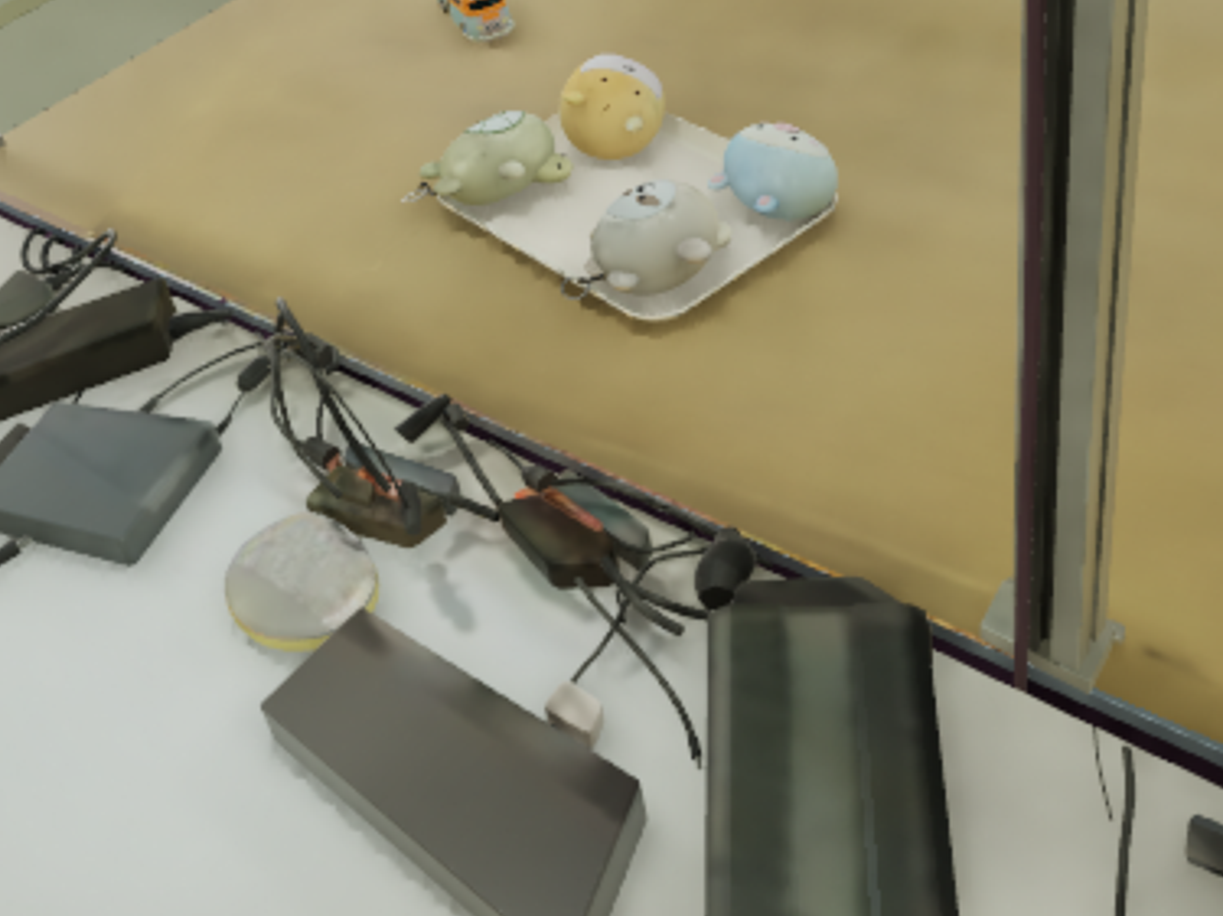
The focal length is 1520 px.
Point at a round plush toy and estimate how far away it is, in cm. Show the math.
Pixel: (611, 112)
Edges: (574, 146), (648, 71)
Span in the image = √((648 − 574)² + (146 − 71)²) = 105 px
Actual span ≈ 9.2 cm
Depth = focal length × actual span / span in the image = 1520 × 9.2 / 105 = 133.2 cm
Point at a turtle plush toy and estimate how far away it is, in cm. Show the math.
Pixel: (503, 145)
Edges: (426, 179), (553, 140)
Span in the image = √((553 − 426)² + (179 − 140)²) = 133 px
Actual span ≈ 11.6 cm
Depth = focal length × actual span / span in the image = 1520 × 11.6 / 133 = 132.6 cm
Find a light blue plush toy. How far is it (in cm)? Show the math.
Pixel: (781, 180)
Edges: (727, 145), (831, 197)
Span in the image = √((831 − 727)² + (197 − 145)²) = 116 px
Actual span ≈ 9.9 cm
Depth = focal length × actual span / span in the image = 1520 × 9.9 / 116 = 129.7 cm
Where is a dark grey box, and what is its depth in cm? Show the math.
Pixel: (353, 722)
Edges: (410, 860), (536, 717)
Span in the image = √((536 − 410)² + (860 − 717)²) = 191 px
Actual span ≈ 10.2 cm
Depth = focal length × actual span / span in the image = 1520 × 10.2 / 191 = 81.2 cm
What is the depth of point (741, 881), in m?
0.750
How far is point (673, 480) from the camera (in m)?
1.028
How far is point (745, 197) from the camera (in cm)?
123.2
